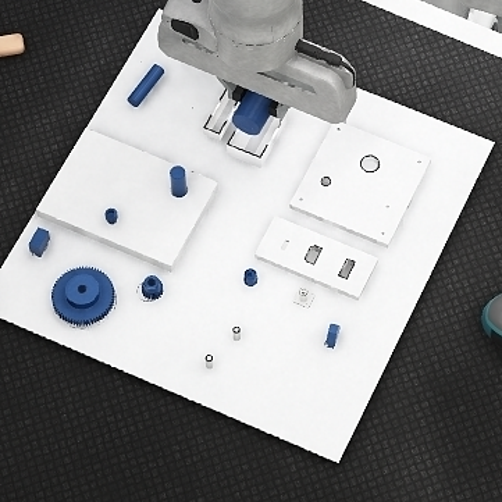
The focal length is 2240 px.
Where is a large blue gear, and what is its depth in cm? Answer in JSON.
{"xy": [93, 299], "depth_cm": 216.0}
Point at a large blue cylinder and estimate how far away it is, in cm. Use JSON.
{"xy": [249, 116], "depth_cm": 220.7}
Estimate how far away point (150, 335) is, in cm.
216.4
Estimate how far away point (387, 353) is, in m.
2.17
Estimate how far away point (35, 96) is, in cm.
230.9
